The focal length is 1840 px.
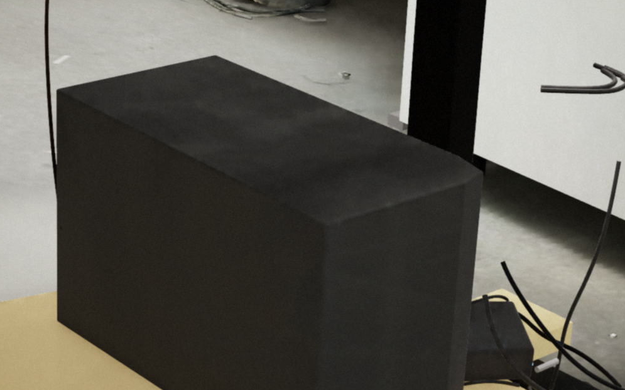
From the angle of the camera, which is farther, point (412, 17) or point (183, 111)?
point (412, 17)

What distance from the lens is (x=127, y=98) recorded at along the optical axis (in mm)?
2328

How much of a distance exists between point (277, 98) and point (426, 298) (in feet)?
1.211

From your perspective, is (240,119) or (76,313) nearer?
(240,119)

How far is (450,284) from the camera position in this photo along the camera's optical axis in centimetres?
216.2

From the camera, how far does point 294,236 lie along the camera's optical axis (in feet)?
6.670

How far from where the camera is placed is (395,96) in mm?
3751

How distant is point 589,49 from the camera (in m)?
2.912

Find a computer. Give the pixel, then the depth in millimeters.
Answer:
[290,186], 2083 millimeters

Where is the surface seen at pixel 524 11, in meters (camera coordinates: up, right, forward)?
(0.300, 0.345, 3.006)

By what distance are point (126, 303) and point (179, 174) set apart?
23.5cm

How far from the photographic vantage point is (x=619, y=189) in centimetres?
292.6

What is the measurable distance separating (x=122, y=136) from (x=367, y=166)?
1.031 feet

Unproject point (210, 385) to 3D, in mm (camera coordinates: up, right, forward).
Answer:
(-230, -124, 2224)

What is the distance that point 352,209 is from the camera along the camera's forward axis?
6.664 ft

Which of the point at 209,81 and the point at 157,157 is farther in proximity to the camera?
the point at 209,81

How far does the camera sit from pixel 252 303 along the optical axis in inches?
83.53

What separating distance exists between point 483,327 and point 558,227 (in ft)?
2.564
